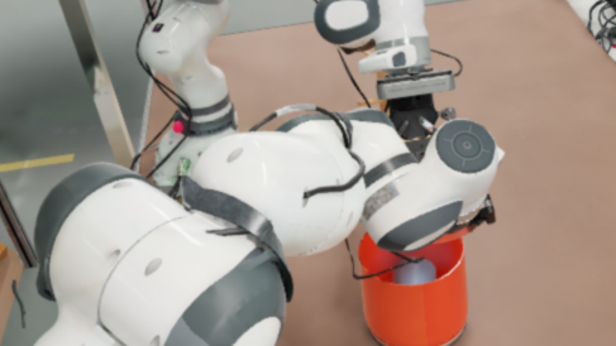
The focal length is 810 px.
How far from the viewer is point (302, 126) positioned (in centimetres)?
79.6

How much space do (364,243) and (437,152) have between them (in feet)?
1.686

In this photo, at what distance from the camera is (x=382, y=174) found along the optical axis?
0.926 metres

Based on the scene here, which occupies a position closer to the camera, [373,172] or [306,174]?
[306,174]

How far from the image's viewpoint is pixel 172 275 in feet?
1.910

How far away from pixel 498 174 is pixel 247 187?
1.201 metres

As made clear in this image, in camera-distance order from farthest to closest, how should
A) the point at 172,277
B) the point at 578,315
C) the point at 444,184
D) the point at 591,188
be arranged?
1. the point at 591,188
2. the point at 578,315
3. the point at 444,184
4. the point at 172,277

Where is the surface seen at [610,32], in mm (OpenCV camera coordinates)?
(816, -382, 2156)

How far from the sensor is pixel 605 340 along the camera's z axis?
1343mm

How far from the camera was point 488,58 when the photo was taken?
2.137 m

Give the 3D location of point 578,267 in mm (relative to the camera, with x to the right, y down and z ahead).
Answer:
(508, 177, 1488)

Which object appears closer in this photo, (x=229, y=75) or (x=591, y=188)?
(x=591, y=188)

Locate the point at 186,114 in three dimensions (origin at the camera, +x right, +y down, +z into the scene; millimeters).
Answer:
(-258, -125, 1762)

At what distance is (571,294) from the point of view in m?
1.436

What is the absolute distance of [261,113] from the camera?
6.779ft

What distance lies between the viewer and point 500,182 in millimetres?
1719

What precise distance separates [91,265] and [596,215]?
1.236 m

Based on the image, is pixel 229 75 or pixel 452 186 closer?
pixel 452 186

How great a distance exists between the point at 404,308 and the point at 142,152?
89.7 centimetres

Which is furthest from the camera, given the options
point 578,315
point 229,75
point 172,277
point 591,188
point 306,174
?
point 229,75

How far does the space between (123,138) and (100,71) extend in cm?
26.8

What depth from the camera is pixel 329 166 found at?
0.698 meters

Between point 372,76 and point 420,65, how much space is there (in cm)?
83.7
